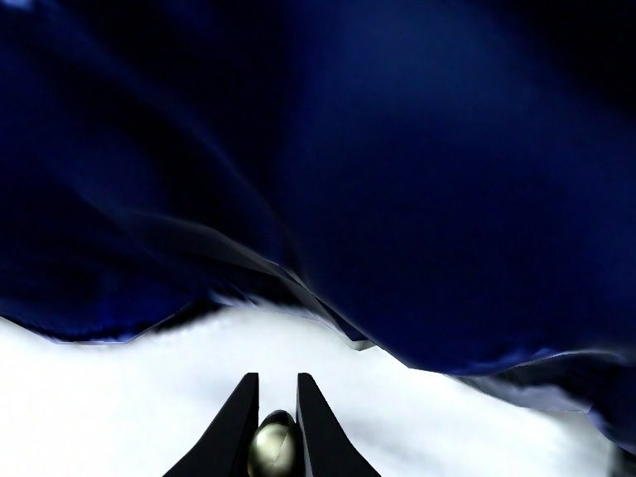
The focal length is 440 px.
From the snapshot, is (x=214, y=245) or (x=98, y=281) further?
(x=98, y=281)

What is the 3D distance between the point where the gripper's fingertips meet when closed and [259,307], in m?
0.11

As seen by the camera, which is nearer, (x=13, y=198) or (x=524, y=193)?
(x=524, y=193)

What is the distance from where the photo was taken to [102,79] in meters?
0.13

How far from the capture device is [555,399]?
0.20m

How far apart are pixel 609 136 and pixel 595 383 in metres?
0.12

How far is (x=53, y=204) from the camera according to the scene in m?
0.17

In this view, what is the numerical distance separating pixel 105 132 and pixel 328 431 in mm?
117

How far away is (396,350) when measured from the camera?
0.463 ft

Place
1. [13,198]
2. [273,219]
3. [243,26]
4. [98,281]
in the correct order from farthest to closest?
[98,281] → [13,198] → [273,219] → [243,26]

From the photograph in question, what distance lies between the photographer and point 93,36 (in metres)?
0.11

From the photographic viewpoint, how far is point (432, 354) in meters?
0.14

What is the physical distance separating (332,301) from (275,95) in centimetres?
6.7

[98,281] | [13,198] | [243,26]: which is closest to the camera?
[243,26]

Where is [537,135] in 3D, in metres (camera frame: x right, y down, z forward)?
(0.058, -0.027, 0.117)

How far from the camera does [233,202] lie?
14.5 centimetres

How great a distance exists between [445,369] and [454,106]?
80 mm

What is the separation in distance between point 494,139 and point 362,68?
40mm

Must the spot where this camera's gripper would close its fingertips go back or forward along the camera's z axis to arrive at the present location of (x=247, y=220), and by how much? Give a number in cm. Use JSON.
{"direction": "forward", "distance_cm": 3.8}

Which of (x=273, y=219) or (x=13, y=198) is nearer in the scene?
(x=273, y=219)

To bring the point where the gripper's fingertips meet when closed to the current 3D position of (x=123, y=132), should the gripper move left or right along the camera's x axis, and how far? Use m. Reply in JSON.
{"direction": "left", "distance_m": 0.052}

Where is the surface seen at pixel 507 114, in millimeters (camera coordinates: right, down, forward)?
(49, -32, 114)

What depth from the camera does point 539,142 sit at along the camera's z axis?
117 millimetres

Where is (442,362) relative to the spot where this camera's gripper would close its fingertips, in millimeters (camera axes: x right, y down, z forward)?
(49, 0, 28)

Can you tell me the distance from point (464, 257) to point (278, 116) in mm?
66

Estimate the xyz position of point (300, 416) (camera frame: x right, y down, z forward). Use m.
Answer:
(-0.004, 0.036, 0.088)

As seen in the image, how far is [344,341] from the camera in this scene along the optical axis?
0.22 meters
